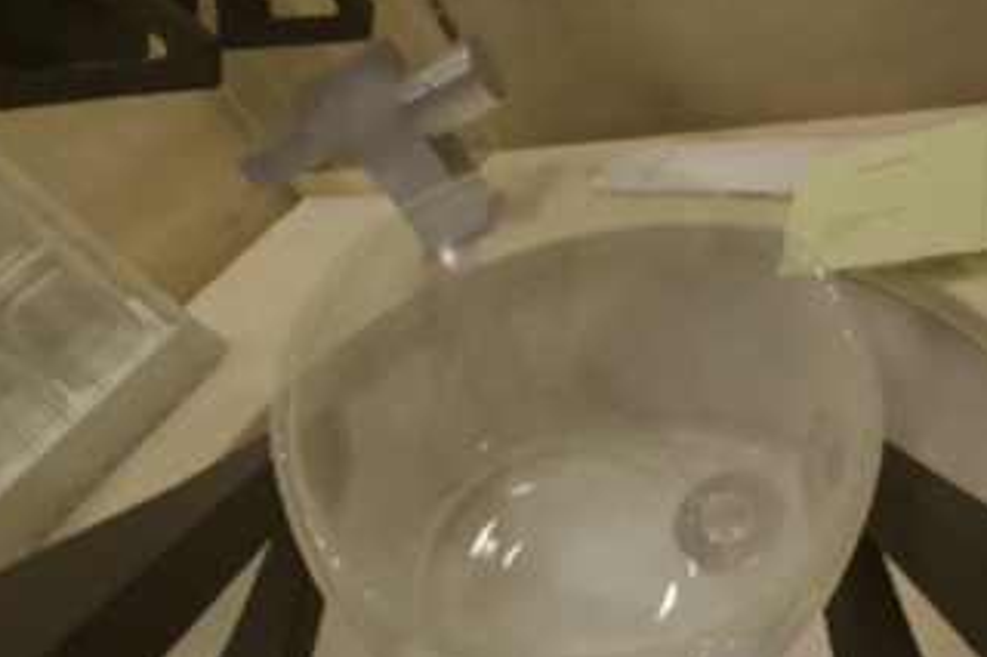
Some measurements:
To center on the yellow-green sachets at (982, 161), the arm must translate right.
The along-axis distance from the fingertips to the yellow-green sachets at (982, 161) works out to eighteen centimetres.
